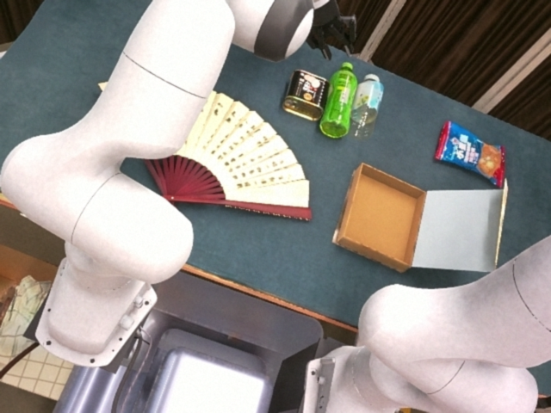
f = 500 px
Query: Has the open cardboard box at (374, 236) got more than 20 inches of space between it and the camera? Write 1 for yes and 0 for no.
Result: 1
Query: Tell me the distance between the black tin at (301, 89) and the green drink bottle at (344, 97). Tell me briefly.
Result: 4.1 inches or so.
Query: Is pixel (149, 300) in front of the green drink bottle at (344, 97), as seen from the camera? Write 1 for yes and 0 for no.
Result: 1
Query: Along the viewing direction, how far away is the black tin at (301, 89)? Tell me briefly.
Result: Looks like 46.4 inches.
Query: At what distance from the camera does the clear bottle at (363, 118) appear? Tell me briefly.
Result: 46.5 inches from the camera.
